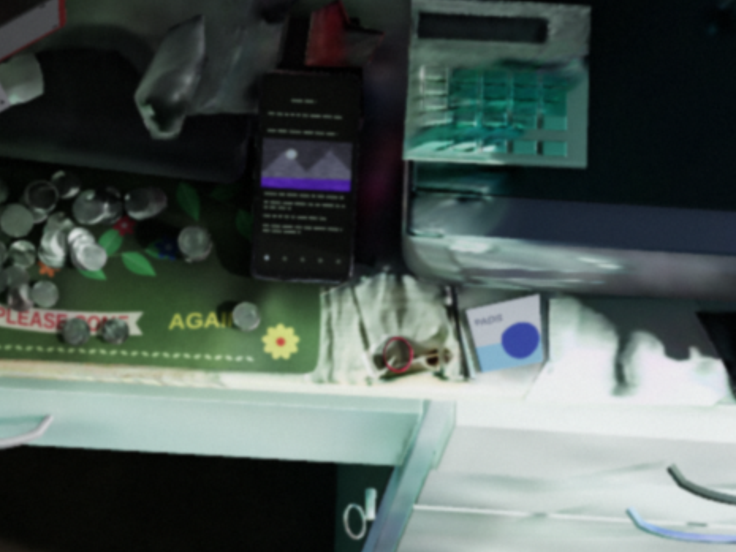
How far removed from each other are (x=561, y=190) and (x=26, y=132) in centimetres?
42.8

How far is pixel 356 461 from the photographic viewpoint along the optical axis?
2.55m

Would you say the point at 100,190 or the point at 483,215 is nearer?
the point at 483,215

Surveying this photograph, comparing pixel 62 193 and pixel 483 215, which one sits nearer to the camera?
pixel 483 215

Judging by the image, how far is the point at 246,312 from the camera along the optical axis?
2386mm

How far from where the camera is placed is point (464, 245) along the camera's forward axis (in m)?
2.27

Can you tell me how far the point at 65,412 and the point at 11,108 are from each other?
0.24 m

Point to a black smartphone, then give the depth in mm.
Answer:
(325,185), 2401 mm

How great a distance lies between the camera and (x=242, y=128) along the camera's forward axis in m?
2.41

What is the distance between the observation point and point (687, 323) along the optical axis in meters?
2.42

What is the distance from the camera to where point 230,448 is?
8.298 ft

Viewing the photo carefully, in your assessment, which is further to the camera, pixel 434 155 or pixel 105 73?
pixel 105 73

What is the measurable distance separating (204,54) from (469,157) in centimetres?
22.4

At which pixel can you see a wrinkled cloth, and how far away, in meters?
(353, 312), 2.401 meters

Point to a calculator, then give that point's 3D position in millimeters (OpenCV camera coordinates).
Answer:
(481,52), at (83, -163, 2278)

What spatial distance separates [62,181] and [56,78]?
0.262 feet

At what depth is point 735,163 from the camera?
2.28 meters

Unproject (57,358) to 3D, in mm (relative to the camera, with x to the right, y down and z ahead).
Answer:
(-236, 63, 2368)

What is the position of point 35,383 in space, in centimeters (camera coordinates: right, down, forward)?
(-25.5, 8.3, 239.0)

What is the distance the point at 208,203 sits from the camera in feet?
7.93
